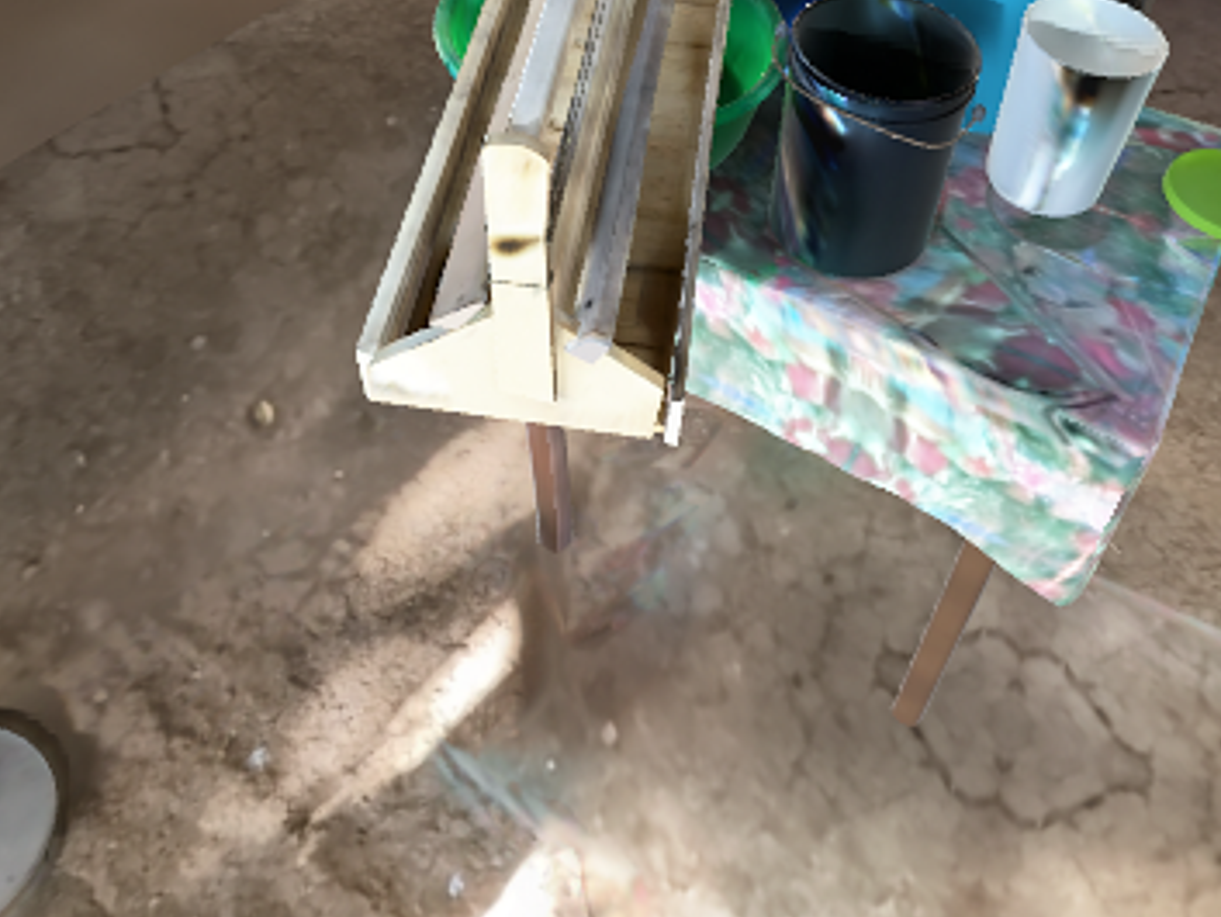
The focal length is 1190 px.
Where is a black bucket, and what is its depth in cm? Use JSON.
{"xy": [869, 174], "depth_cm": 101.0}
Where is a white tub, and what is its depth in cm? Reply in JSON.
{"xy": [1077, 98], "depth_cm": 107.4}
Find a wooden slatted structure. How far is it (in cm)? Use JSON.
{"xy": [537, 167], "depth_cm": 64.0}
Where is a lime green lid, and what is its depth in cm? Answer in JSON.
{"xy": [1208, 198], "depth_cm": 122.3}
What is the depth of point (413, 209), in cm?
87.8
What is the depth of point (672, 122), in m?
1.038
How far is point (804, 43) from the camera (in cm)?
104.7
